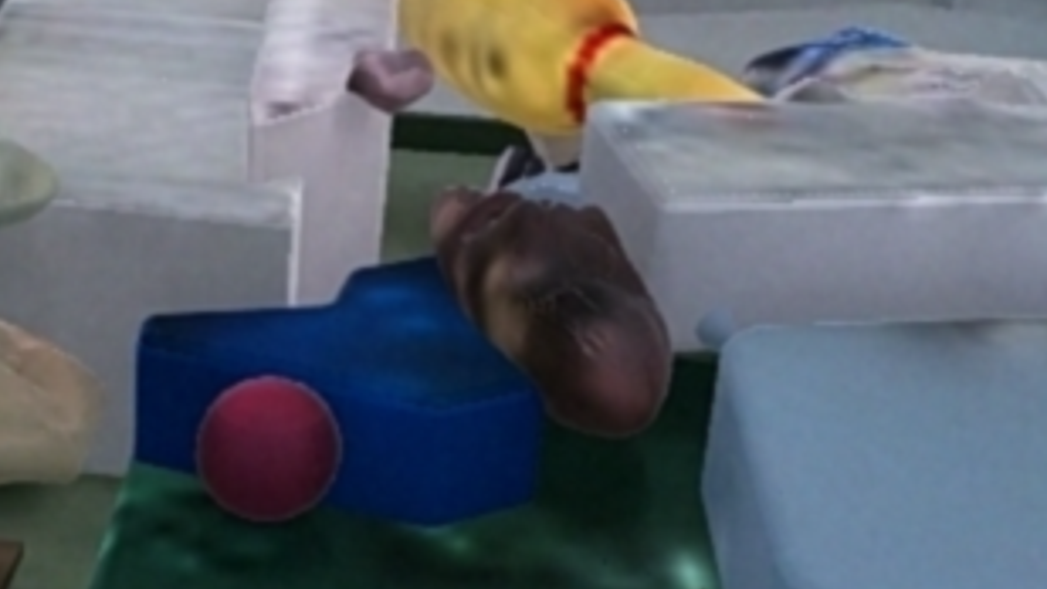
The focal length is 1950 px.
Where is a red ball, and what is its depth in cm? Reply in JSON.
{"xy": [296, 445], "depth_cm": 31.2}
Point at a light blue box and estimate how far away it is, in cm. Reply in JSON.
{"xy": [984, 499], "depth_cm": 31.3}
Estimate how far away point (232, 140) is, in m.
0.396
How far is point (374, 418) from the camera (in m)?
0.337
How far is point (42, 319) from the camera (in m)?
0.369
